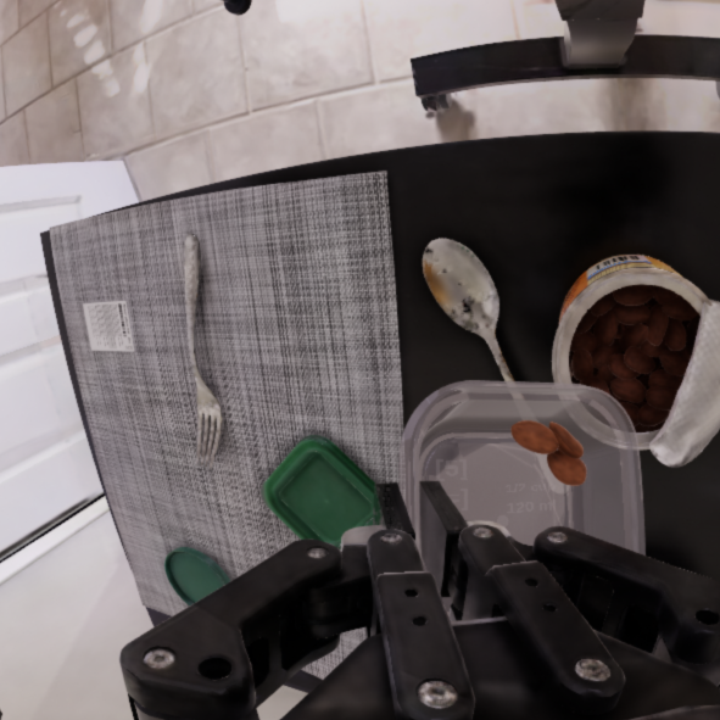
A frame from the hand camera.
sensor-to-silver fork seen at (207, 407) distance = 40.2 centimeters
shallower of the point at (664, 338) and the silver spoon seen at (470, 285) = the point at (664, 338)
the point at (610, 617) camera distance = 10.4 centimeters
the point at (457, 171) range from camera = 28.1 centimeters
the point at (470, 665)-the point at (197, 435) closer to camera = the point at (470, 665)
